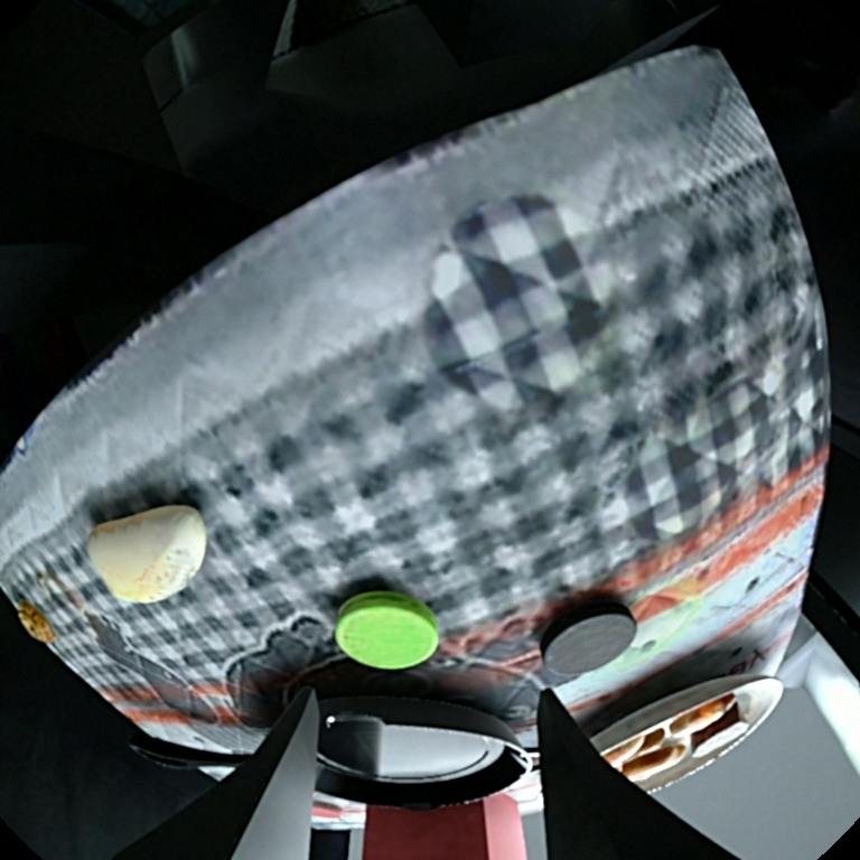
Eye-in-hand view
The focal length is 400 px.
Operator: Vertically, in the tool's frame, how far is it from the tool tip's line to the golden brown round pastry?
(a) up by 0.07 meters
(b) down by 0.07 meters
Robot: (b) down by 0.07 meters
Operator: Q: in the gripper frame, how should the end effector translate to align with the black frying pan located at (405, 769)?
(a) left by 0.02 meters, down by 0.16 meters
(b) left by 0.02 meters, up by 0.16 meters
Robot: (a) left by 0.02 meters, down by 0.16 meters
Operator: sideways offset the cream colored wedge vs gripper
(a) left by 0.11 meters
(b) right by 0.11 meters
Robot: (a) left by 0.11 meters
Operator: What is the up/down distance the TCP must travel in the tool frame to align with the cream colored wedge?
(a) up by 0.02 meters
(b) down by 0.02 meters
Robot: (a) up by 0.02 meters
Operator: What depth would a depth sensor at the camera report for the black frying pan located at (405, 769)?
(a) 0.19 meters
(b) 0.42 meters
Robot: (a) 0.19 meters
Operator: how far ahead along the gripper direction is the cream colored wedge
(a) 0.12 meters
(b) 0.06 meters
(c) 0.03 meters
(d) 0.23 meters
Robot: (c) 0.03 meters
